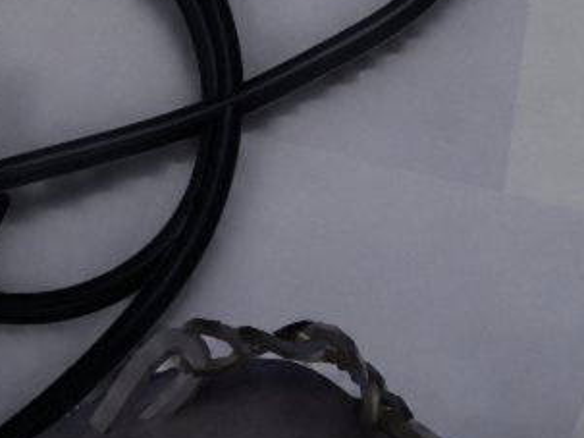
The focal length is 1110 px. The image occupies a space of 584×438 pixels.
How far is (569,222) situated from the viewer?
227 millimetres

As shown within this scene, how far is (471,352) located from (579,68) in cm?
7.0

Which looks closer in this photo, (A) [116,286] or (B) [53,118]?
(A) [116,286]

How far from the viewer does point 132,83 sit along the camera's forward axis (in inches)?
10.04

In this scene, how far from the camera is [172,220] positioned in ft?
0.762

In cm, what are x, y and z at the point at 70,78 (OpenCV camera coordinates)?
(-5.2, -3.3, 25.8)

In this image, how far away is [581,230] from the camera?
0.740 feet

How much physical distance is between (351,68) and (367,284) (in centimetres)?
5.3

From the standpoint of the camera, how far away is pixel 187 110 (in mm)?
236

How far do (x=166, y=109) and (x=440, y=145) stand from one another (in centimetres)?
6.2

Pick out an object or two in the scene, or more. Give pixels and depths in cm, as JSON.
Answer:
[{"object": "black cable", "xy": [49, 413], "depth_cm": 21.6}]

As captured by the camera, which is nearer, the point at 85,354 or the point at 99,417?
the point at 99,417

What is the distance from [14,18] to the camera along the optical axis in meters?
0.267

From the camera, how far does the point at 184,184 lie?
242 mm

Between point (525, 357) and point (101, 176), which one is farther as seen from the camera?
point (101, 176)

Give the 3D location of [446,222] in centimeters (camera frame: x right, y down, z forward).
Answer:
(3.2, 0.1, 23.0)

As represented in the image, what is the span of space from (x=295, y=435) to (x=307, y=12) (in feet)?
0.599

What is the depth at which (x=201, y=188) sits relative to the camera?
0.231 metres
